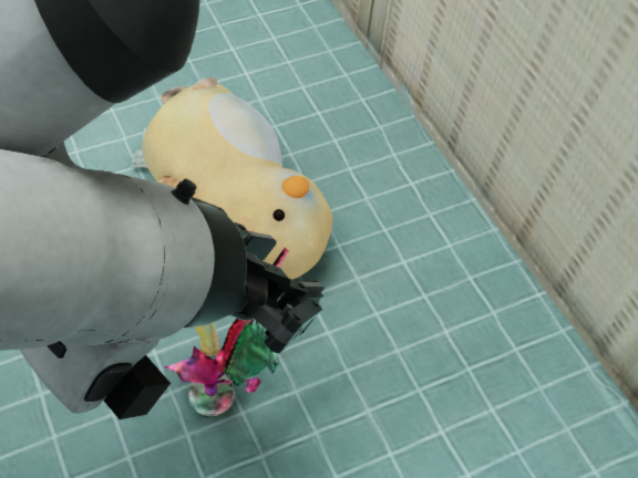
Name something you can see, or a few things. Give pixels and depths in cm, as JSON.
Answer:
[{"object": "colourful toy", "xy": [207, 396], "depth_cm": 67.5}]

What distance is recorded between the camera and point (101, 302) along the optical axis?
0.385 meters

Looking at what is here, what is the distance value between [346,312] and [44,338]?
39.6 cm

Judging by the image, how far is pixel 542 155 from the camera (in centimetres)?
73.6

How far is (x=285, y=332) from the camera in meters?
0.514

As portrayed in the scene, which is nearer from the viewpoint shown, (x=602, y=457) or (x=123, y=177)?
(x=123, y=177)

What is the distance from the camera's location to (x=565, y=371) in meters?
0.723

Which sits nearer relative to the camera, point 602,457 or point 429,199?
point 602,457

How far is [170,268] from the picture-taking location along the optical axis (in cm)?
41.8

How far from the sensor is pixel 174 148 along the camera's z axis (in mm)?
727

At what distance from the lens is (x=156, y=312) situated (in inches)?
16.65

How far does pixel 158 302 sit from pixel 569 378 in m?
0.427

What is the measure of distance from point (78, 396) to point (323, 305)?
1.039ft

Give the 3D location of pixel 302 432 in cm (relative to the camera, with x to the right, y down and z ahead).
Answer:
(-1.3, 15.4, 67.9)

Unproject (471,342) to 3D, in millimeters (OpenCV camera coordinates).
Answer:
(131, 89, 732)

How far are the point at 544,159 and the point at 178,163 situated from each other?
1.029ft

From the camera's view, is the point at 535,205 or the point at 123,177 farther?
the point at 535,205

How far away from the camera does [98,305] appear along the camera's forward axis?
15.09 inches
